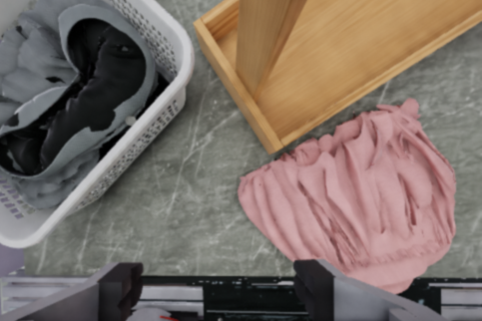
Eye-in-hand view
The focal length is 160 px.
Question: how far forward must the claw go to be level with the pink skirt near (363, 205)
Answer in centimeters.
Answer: About 16.0cm

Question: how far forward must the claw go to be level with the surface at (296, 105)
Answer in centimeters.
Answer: About 17.6cm

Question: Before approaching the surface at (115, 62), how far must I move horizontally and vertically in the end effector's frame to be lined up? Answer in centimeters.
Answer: Left by 13.4cm; up by 19.7cm

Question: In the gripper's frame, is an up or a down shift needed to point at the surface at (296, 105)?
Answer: Up

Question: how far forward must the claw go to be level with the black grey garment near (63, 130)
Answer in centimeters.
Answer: About 13.6cm

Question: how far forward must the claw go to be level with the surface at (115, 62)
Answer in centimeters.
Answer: About 12.6cm

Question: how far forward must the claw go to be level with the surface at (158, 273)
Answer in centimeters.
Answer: About 23.2cm

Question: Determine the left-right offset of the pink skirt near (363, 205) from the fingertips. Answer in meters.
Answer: Right by 0.231m

